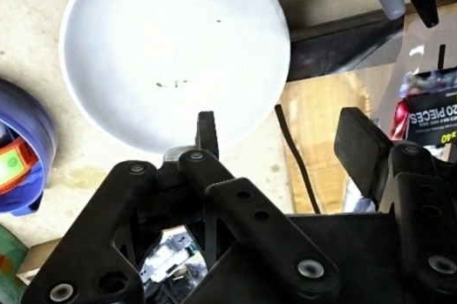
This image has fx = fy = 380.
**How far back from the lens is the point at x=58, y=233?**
About 41 cm

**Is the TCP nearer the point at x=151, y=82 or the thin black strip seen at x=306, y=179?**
The point at x=151, y=82

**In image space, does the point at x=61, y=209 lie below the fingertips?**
Yes

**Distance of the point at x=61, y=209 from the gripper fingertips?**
About 29 cm

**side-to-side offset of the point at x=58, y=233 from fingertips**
18 cm to the left

